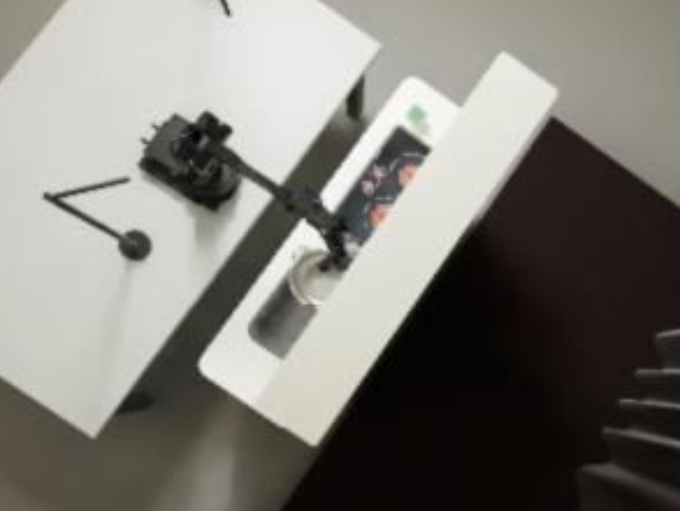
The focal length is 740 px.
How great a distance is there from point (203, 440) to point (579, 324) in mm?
1139

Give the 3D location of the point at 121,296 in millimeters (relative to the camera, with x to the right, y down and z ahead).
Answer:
(-479, 96, 1731)

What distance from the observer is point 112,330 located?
172.0 cm

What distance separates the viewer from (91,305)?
68.08 inches

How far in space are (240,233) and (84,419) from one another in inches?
20.98

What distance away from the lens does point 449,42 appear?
2.27 metres

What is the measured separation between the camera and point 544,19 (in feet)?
7.47

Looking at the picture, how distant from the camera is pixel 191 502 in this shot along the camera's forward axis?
6.829ft

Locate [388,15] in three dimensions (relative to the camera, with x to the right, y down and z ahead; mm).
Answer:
(158, -719, 2285)

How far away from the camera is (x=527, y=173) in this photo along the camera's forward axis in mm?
2199

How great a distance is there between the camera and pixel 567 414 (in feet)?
6.85

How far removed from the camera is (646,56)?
7.396 ft

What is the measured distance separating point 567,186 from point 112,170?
1.27 meters

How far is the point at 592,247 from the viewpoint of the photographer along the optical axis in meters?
2.16

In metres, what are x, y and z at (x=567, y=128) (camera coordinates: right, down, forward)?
(0.700, -0.385, 2.218)
